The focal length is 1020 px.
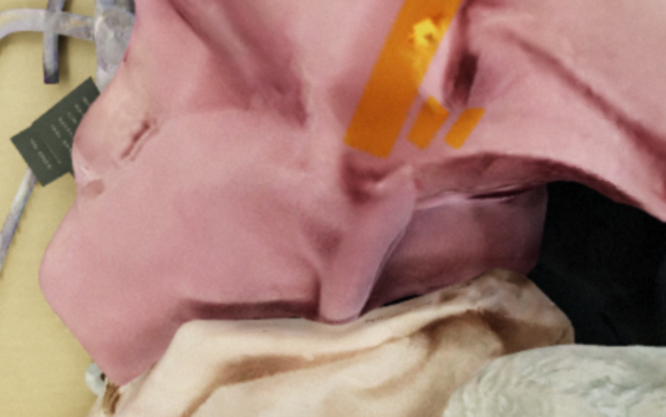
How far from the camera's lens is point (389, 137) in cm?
25.2

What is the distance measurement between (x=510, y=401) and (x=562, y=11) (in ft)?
0.301

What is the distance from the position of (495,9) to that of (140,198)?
122 millimetres

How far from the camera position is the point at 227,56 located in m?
0.265

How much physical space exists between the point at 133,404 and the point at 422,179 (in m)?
0.106

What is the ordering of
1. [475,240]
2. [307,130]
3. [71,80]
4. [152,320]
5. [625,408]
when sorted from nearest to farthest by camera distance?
1. [625,408]
2. [307,130]
3. [475,240]
4. [152,320]
5. [71,80]

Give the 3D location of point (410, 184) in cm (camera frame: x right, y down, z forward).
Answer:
(2.0, -0.6, 25.7)

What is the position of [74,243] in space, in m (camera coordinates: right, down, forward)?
(-0.079, 0.011, 0.317)

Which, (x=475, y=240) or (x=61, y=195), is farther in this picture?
(x=61, y=195)

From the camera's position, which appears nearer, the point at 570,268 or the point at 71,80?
the point at 570,268

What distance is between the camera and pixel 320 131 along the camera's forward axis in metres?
0.255

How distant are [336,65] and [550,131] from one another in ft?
0.173

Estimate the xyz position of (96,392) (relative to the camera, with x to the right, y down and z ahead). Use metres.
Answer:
(-0.082, 0.064, 0.356)

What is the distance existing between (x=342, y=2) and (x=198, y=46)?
5.7 cm

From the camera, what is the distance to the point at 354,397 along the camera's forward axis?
0.271m

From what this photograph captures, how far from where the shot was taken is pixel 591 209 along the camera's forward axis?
29.2 centimetres

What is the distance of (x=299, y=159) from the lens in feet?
0.854

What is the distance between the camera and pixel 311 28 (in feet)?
0.786

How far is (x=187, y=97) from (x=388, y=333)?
86 millimetres

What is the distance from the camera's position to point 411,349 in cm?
27.0

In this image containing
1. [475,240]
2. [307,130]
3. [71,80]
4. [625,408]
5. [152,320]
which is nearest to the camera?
[625,408]

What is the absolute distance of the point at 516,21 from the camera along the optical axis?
0.227m

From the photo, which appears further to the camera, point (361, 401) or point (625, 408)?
point (361, 401)
